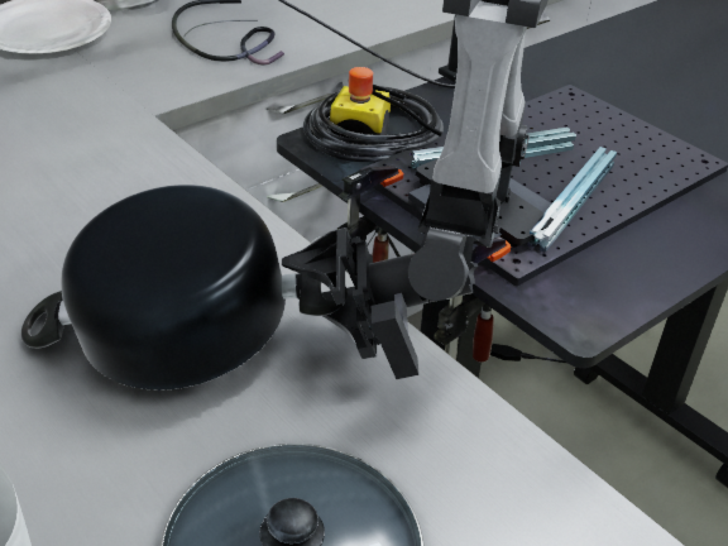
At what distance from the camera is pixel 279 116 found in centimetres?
172.1

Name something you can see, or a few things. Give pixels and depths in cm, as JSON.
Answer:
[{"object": "black pot", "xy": [158, 305], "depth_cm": 94.8}, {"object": "white plate", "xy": [86, 24], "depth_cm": 174.0}]

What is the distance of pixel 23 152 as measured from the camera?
1398 mm

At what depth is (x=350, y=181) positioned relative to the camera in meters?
1.230

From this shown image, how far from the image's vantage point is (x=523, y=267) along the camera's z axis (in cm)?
115.8

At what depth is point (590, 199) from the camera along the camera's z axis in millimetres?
1287

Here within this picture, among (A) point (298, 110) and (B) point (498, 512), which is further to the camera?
(A) point (298, 110)

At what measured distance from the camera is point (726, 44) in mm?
1745

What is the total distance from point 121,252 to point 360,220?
387mm

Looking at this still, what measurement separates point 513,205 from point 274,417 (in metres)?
0.437

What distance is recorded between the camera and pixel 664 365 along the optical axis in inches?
83.52

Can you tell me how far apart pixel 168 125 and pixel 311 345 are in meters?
0.595

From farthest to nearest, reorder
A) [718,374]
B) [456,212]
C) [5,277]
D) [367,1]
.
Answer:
[718,374]
[367,1]
[5,277]
[456,212]

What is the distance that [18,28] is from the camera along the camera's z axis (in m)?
1.714

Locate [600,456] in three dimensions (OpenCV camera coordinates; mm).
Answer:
(553, 429, 2189)

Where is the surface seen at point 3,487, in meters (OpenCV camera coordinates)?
(-0.241, 0.143, 0.621)

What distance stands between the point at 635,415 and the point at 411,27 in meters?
1.115

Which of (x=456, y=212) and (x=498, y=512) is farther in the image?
(x=456, y=212)
